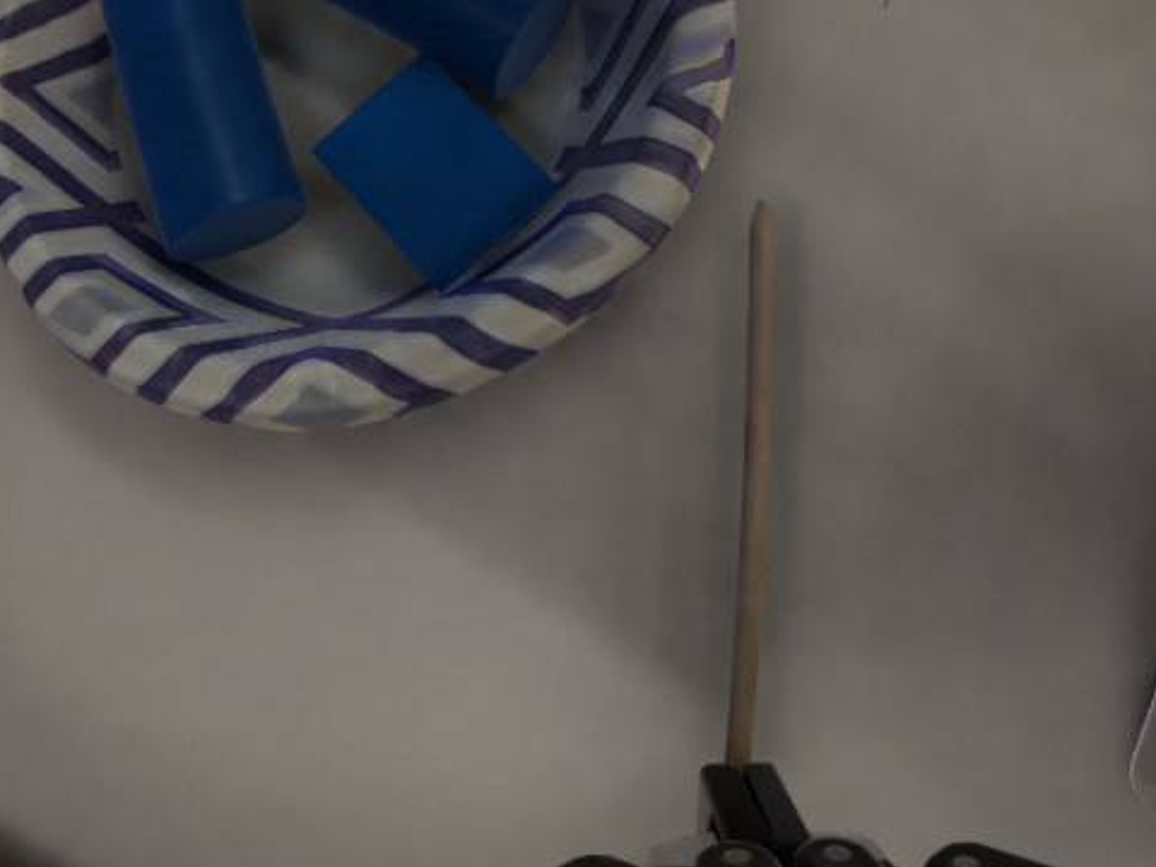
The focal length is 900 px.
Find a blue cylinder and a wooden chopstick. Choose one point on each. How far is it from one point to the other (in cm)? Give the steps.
Blue cylinder: at (490, 3), depth ≈ 14.3 cm
Wooden chopstick: at (750, 591), depth ≈ 15.5 cm
Gap in the image plane ≈ 11.4 cm
Depth gap = 15.5 - 14.3 = 1.2 cm
Total distance = √(gap in the image plane² + depth gap²) = √(11.4² + 1.2²) = 11.5 cm
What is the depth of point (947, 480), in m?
0.183
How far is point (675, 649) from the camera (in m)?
0.188
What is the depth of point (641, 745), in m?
0.190
